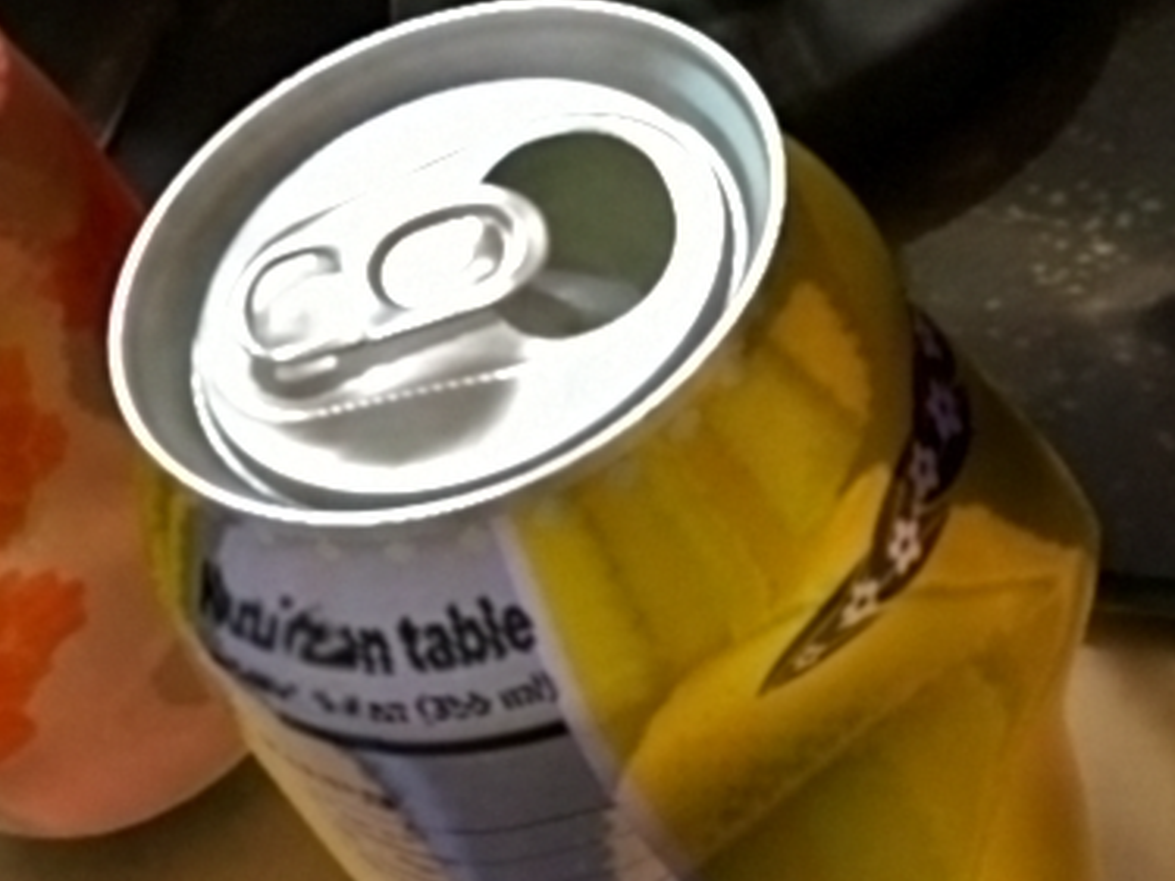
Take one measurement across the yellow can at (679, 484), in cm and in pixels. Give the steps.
Real size ≈ 7.7 cm
Edges: (135, 484), (1077, 484)
Apparent size = 1077 - 135 = 942 px
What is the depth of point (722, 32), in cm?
31.0
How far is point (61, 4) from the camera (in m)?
0.434
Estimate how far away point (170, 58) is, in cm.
40.2
